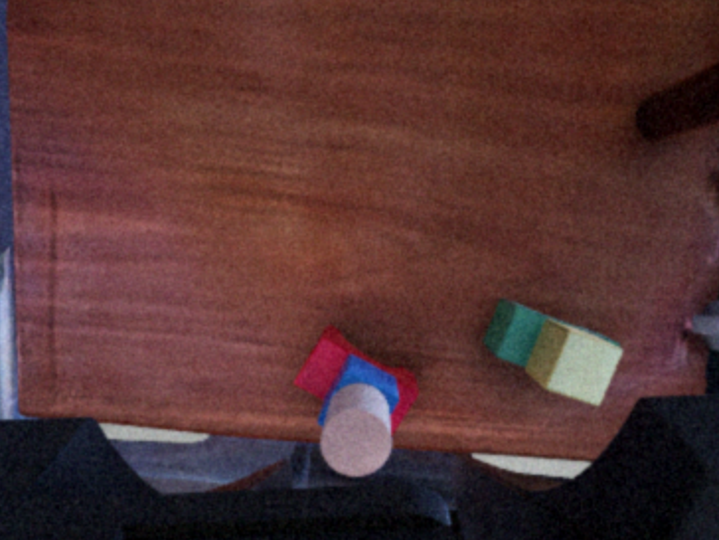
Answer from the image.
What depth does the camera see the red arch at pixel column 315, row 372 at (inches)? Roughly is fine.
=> 9 inches
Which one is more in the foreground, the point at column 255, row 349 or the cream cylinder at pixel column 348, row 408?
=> The cream cylinder at pixel column 348, row 408
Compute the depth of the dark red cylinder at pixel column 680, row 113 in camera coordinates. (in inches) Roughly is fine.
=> 8 inches
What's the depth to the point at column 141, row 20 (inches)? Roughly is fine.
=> 10 inches
